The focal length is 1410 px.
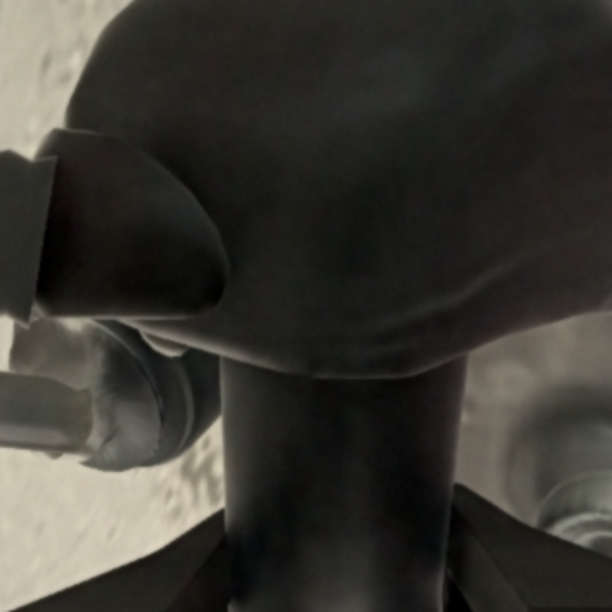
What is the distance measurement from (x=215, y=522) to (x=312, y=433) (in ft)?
0.120

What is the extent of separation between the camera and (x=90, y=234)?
0.134 m

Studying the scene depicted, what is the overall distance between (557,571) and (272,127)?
5.3cm

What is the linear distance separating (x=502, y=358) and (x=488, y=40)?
0.095 meters

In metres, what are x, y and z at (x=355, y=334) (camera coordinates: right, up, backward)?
(0.005, -0.003, -0.141)

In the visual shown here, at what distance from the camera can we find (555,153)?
5.63 inches

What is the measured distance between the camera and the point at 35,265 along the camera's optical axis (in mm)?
130

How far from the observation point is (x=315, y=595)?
0.170 metres

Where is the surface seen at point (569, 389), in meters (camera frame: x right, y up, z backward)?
(0.041, -0.013, -0.219)

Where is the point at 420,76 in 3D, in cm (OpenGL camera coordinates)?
(1.1, 2.1, -13.1)

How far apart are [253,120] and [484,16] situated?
0.081ft

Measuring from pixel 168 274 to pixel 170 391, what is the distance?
5.7 cm

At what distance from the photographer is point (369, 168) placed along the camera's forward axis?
131 mm

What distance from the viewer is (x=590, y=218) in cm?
15.5

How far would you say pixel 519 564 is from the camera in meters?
0.146

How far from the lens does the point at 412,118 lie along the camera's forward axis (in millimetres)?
130

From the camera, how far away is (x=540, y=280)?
0.153 meters
